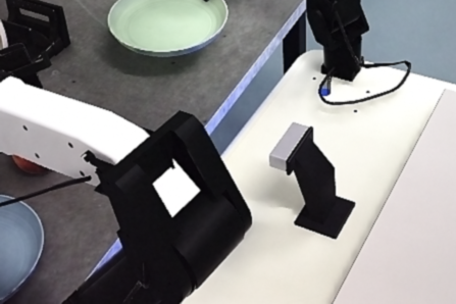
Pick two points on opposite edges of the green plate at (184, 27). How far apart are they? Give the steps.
True span ~ 19.6 cm
Edge pixels: (108, 19), (227, 19)
Span in pixels = 227 - 108 = 119 px
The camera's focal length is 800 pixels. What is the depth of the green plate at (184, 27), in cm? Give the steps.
Distance = focal length * true span / span in pixels = 800 * 19.6 / 119 = 131.8 cm
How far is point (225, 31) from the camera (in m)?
1.409
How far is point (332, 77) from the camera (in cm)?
126.8
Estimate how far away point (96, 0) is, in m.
1.504
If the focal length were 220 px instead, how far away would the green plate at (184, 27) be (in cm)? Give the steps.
Distance = focal length * true span / span in pixels = 220 * 19.6 / 119 = 36.2 cm
